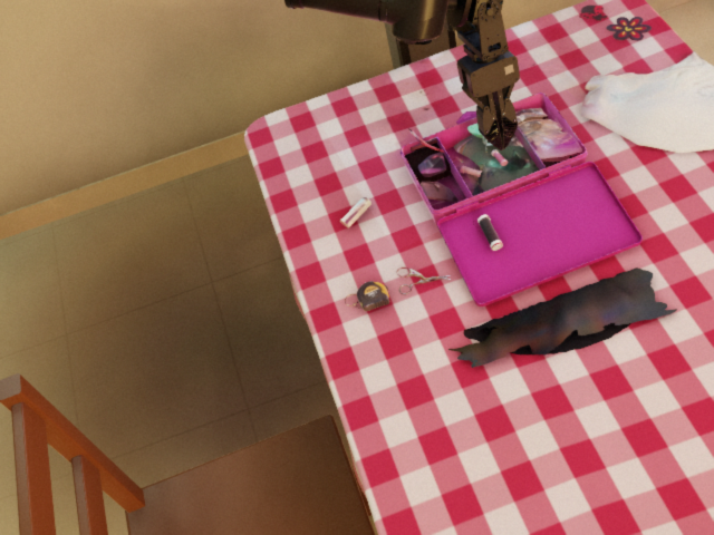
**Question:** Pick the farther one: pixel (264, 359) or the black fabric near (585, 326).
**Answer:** pixel (264, 359)

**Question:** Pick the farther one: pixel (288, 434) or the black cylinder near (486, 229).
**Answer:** pixel (288, 434)

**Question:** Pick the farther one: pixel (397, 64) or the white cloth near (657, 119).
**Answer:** pixel (397, 64)

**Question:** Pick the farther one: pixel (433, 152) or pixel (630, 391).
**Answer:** pixel (433, 152)

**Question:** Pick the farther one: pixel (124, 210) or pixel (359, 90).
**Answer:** pixel (124, 210)

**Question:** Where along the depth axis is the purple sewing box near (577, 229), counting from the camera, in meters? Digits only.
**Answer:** 1.34

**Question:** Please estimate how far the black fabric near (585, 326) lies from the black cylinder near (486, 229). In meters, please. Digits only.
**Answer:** 0.23

